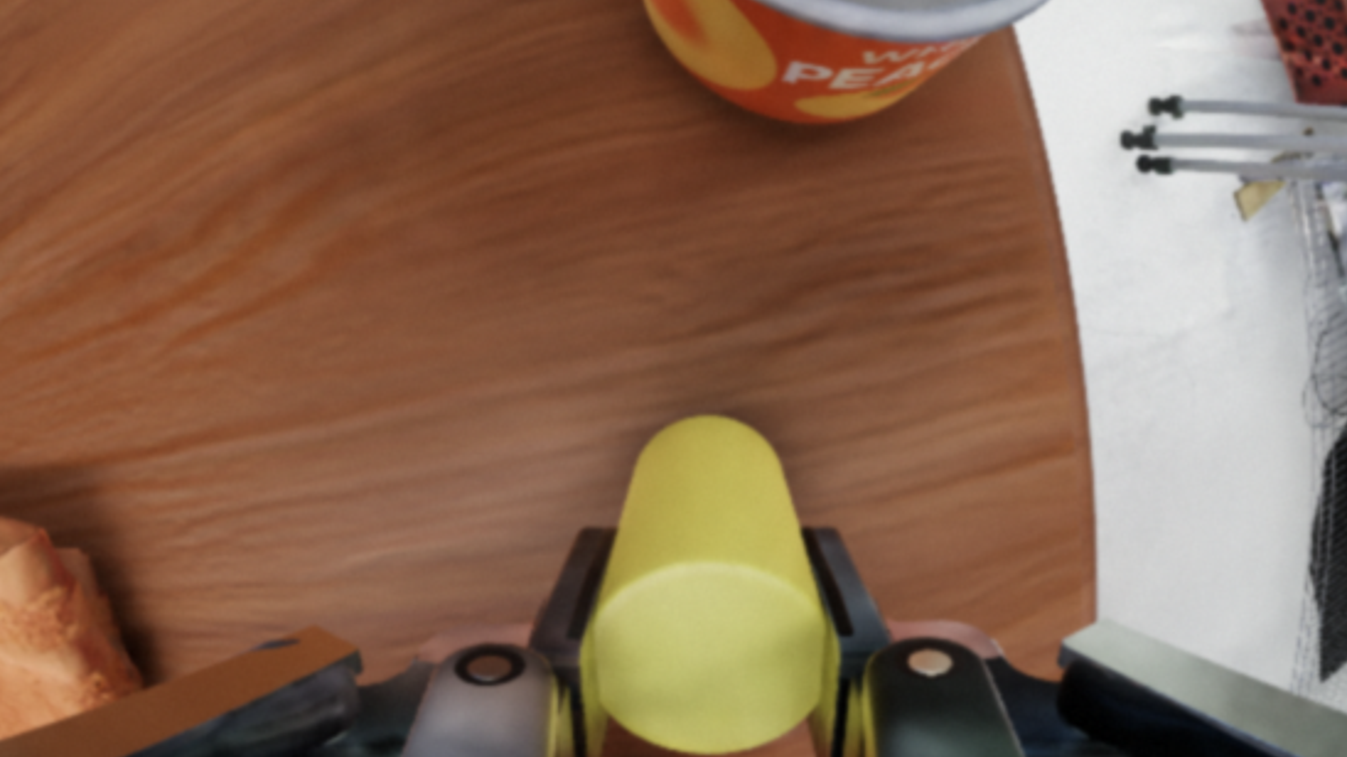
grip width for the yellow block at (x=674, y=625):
2.5cm
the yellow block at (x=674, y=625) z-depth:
7.3cm
